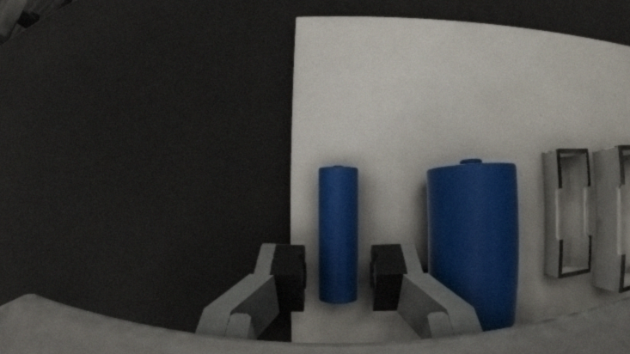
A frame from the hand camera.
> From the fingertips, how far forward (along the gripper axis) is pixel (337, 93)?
about 5 centimetres
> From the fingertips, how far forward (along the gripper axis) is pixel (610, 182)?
about 1 centimetre
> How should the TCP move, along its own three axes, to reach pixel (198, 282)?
left 6 centimetres, down 3 centimetres and forward 1 centimetre
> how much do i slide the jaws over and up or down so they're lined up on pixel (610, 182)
right 12 centimetres and up 2 centimetres
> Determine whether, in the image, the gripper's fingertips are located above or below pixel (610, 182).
below
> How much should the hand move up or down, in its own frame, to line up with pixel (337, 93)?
up 5 centimetres
